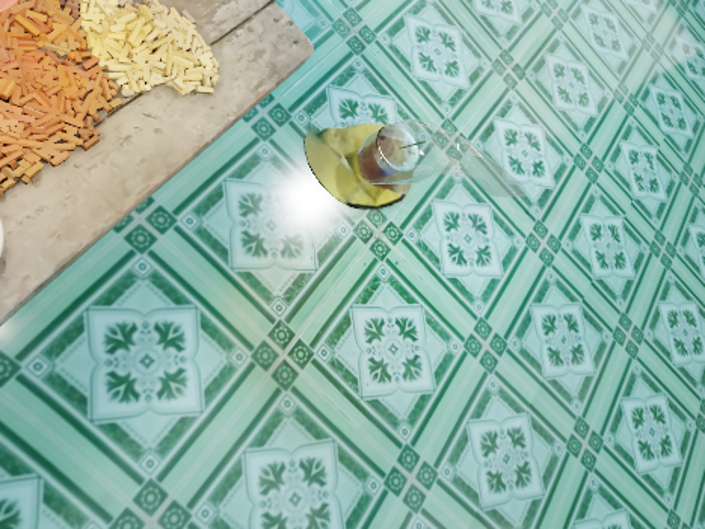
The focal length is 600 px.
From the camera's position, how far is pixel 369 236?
112.7 centimetres

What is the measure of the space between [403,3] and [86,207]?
1.030 meters

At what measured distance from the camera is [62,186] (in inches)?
21.78

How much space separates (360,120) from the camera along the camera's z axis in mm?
1195

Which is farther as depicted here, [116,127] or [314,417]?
[314,417]

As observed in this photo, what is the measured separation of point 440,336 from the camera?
1.151 meters

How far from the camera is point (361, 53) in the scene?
1.248 meters

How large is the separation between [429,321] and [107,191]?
71.3 cm

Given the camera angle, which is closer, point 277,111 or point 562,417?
point 277,111

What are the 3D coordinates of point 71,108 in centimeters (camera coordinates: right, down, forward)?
(-27.9, -15.5, 57.4)

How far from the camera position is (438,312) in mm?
1165

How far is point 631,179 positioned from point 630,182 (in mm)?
14

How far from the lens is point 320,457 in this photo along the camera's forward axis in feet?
3.132

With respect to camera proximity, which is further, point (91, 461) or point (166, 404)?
point (166, 404)

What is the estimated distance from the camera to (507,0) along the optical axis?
1.572 m

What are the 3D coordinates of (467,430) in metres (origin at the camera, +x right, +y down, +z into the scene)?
(0.210, 0.305, 1.123)

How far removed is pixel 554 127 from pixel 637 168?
1.008 feet

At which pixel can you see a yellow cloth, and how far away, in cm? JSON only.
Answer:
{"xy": [337, 173], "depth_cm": 112.1}
